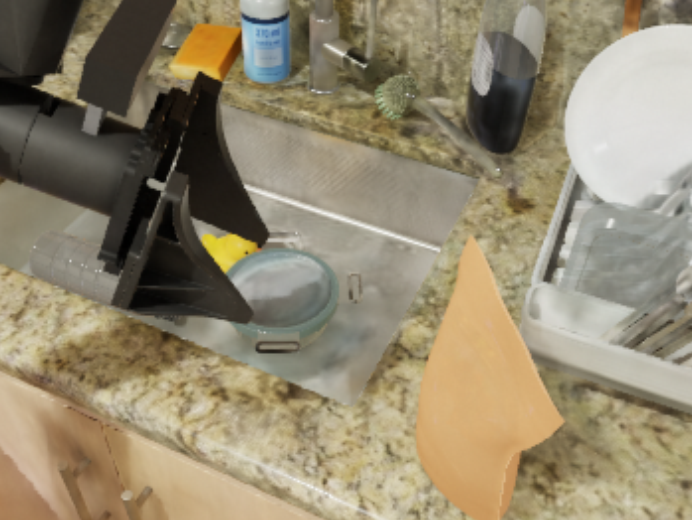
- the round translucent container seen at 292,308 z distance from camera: 89.5 cm
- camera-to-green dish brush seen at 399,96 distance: 96.5 cm
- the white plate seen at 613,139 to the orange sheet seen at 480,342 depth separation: 25.9 cm
